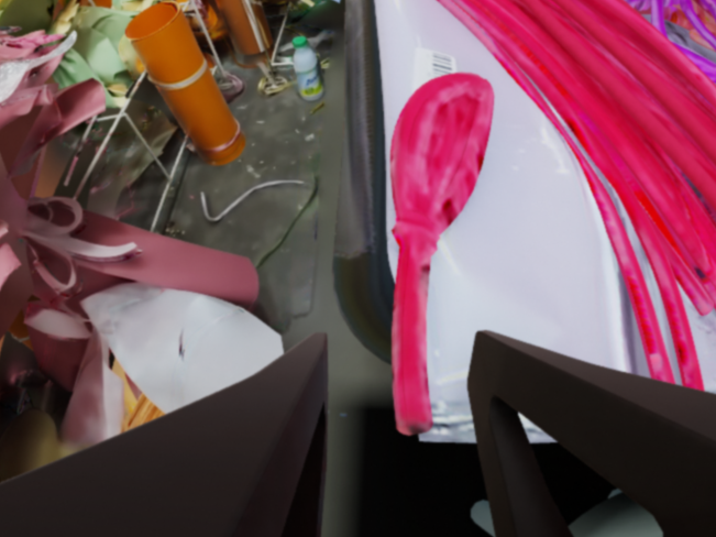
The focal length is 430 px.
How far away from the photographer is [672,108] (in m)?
0.13

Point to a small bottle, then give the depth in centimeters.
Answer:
(306, 81), 87.4 centimeters

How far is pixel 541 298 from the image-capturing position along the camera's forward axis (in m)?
0.14

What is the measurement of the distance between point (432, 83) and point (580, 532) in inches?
9.88

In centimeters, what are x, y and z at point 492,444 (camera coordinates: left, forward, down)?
(-2.5, 7.1, 3.2)

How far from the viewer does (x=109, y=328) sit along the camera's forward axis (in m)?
0.39

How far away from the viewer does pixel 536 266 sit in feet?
0.46

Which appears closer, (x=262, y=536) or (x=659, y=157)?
(x=262, y=536)

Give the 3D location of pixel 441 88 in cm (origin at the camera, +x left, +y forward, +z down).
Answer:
(-2.8, 13.5, -6.0)

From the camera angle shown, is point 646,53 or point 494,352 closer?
point 494,352

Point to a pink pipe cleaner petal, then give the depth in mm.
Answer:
[432, 143], 136 mm

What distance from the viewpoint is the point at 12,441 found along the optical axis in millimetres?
325

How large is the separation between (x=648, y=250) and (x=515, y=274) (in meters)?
0.05

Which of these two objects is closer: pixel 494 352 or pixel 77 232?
pixel 494 352

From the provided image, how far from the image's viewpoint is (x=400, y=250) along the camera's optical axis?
0.425ft

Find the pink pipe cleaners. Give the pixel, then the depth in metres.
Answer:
[704,87], 0.128 metres

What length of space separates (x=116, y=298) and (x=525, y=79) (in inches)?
16.29

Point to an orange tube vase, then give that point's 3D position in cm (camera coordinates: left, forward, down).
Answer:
(205,130), at (29.1, 76.2, -26.7)

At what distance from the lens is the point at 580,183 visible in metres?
0.15

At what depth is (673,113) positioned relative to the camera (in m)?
0.13

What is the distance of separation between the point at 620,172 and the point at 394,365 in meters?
0.12
